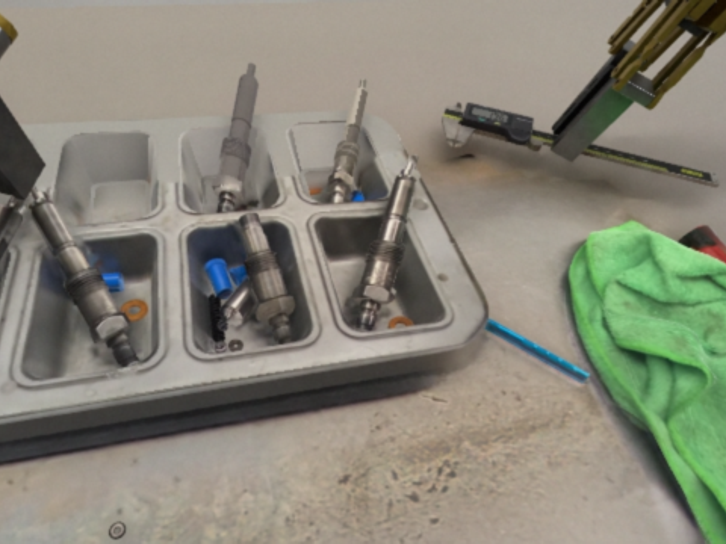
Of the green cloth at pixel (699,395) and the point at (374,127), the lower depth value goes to the green cloth at pixel (699,395).
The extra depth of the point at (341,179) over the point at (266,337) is 6.6 cm.
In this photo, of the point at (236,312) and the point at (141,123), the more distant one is the point at (141,123).
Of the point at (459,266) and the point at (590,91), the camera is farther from the point at (590,91).
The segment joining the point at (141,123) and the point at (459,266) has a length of 25.6 cm.
